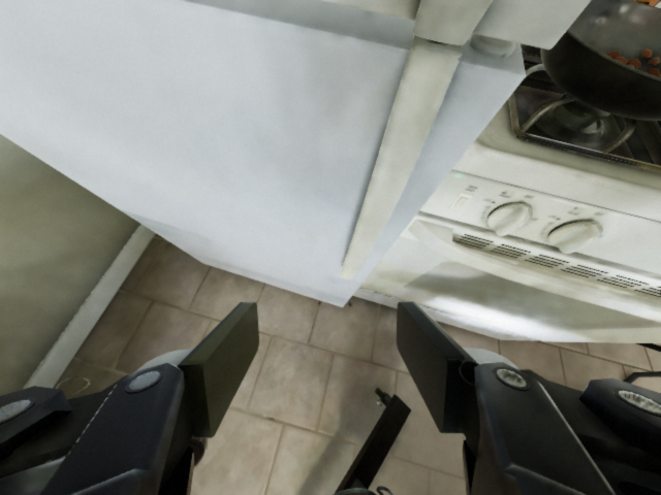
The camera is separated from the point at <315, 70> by 14.0 cm.
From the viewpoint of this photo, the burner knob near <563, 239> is 29.6 cm away.
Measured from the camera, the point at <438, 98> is 12.3 cm away.
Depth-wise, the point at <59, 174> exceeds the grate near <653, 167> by 49.2 cm.
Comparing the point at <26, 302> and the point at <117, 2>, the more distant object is the point at <26, 302>.
